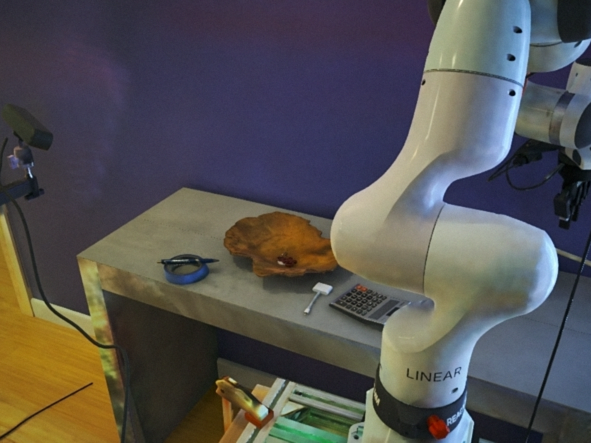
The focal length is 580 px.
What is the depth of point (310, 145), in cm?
154.8
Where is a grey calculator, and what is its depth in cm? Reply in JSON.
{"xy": [358, 307], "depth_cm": 123.9}
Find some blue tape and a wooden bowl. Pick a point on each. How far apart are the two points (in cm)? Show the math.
Blue tape: pixel (172, 277), depth: about 133.7 cm
Wooden bowl: pixel (249, 243), depth: about 145.0 cm
Offset in the image plane: about 18.0 cm
Depth offset = 145.0 - 133.7 = 11.3 cm
Distance = sqrt(offset in the image plane^2 + depth offset^2) = sqrt(18.0^2 + 11.3^2) = 21.3 cm
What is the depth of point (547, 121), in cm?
101.1
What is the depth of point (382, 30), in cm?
133.4
